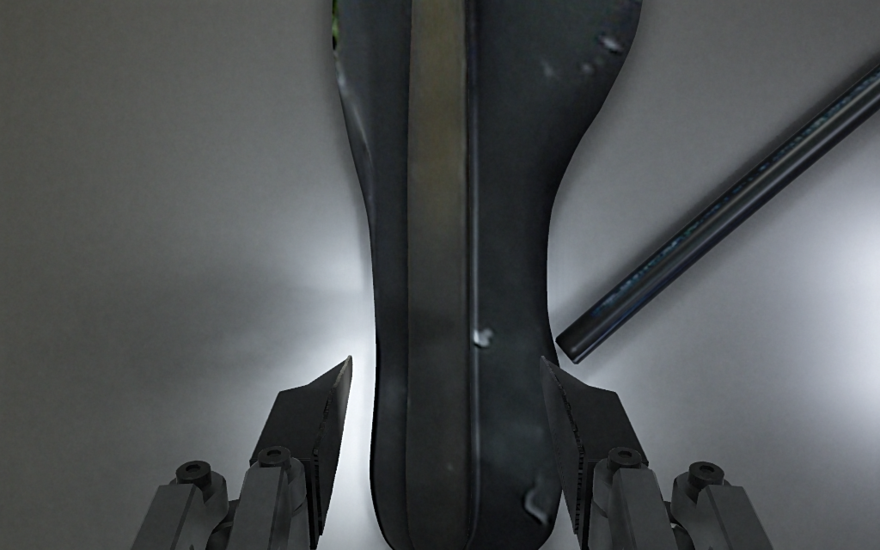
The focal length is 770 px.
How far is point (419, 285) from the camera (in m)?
0.22
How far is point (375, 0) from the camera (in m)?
0.22
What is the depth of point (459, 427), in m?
0.23
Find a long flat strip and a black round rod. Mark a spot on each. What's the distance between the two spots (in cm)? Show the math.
Long flat strip: at (432, 73), depth ≈ 21.7 cm
Black round rod: at (747, 202), depth ≈ 21.8 cm
Difference across the image ≈ 9.6 cm
Depth difference = 21.8 − 21.7 = 0.1 cm
Distance = √(difference across the image² + depth difference²) = √(9.6² + 0.1²) = 9.6 cm
